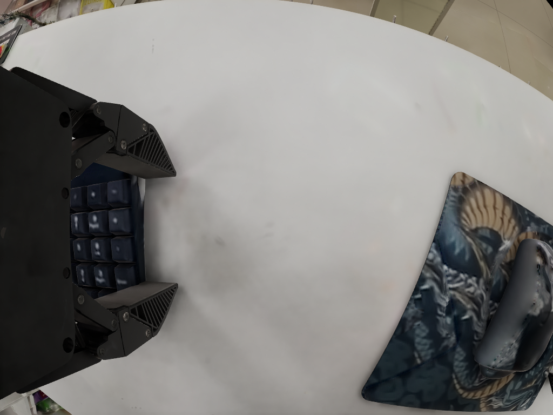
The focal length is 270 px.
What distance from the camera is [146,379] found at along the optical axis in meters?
0.18

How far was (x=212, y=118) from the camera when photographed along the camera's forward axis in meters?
0.19

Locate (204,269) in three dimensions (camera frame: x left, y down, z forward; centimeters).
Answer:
(4.9, 4.3, 17.9)

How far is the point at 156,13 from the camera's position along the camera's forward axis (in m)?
0.20

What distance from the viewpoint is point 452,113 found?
6.80 inches

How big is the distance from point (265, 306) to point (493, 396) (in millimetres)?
237

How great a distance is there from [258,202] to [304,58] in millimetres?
116

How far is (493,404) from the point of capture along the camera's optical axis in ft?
0.48

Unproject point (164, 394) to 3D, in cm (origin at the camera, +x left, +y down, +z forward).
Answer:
(9.4, 15.7, 17.4)

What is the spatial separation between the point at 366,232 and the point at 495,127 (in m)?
0.15

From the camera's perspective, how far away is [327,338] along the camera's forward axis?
0.17m

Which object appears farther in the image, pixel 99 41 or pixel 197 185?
pixel 99 41

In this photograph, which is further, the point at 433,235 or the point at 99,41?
the point at 99,41

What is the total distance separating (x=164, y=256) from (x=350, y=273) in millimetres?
131

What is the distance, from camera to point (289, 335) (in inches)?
6.73

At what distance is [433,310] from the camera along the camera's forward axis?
16.1 cm

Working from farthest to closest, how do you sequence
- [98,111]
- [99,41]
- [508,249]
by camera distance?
[99,41] > [508,249] > [98,111]

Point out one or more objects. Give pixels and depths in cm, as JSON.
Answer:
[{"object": "black mouse", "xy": [522, 342], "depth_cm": 12.2}]
